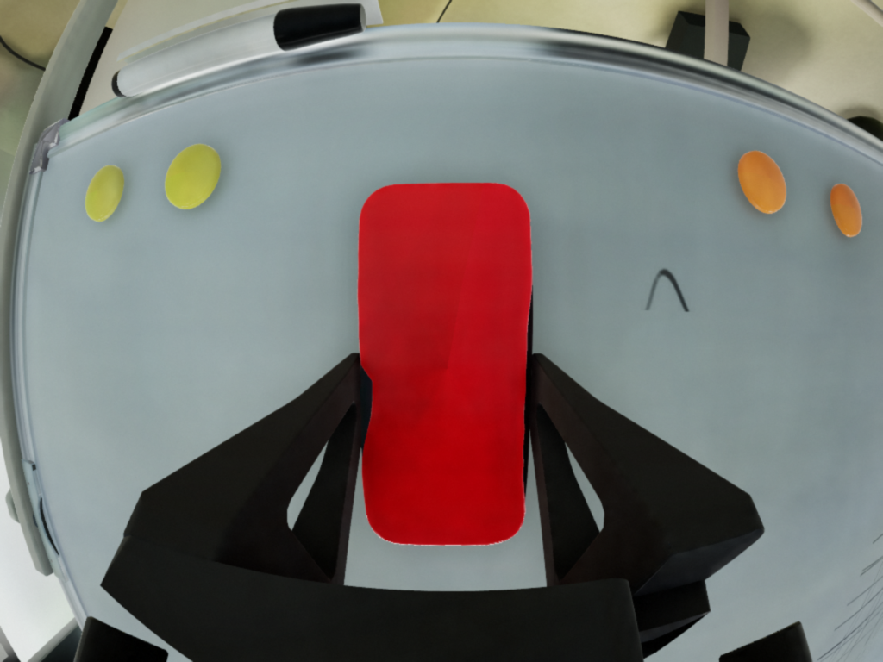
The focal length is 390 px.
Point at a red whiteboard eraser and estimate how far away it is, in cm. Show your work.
Position in the image: (438, 477)
Edges: (360, 364), (532, 364)
Size in the image = 532 − 360 = 172 px
True size ≈ 4.8 cm
Depth = focal length × true size / size in the image = 390 × 4.8 / 172 = 10.9 cm
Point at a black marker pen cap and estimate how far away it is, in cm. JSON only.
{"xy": [338, 21], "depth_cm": 10.9}
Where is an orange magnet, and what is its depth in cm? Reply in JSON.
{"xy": [767, 195], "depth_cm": 11.5}
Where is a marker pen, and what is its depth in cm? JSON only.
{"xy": [186, 52], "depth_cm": 10.9}
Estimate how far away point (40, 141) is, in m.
0.13
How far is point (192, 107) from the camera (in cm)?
13.2
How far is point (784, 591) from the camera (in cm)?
12.2
